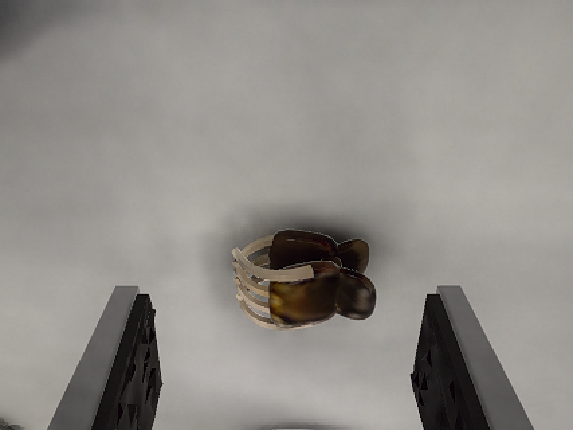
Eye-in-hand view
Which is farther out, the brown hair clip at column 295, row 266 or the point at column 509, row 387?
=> The brown hair clip at column 295, row 266.
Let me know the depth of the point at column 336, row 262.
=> ~11.4 centimetres.
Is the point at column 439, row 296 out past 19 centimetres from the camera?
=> No.
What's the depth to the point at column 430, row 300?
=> ~9.9 centimetres.
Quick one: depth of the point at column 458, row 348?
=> ~8.9 centimetres.
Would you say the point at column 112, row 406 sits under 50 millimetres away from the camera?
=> No.
